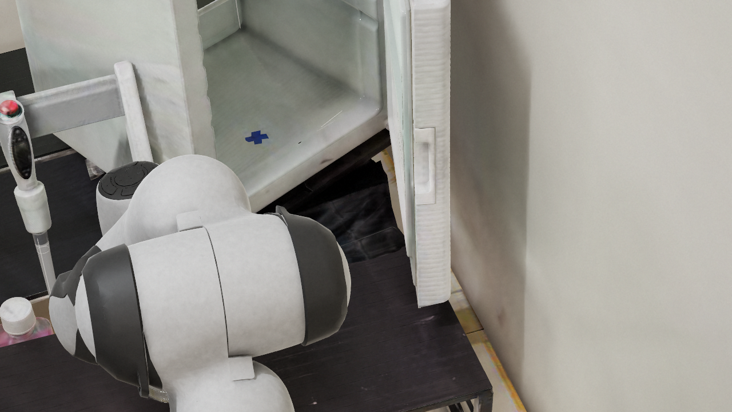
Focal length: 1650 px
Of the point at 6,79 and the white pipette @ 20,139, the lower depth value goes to the white pipette @ 20,139.
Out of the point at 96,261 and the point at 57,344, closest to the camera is the point at 96,261.
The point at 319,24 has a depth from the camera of 2.14 m.
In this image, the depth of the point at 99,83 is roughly 1.90 m.
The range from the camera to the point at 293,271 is 1.29 m.
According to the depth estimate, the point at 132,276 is 1.27 m from the camera.
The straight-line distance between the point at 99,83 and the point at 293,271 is 0.68 m.
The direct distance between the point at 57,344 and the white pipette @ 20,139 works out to 0.27 m.
